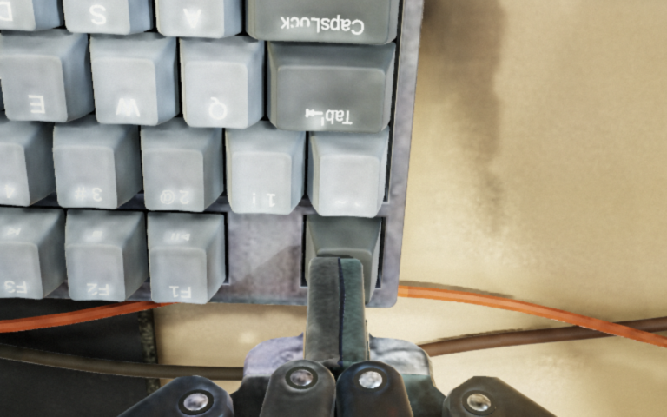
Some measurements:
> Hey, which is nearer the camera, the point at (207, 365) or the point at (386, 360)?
the point at (386, 360)
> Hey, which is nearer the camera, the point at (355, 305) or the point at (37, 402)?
the point at (355, 305)
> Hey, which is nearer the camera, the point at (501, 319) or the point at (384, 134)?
the point at (384, 134)
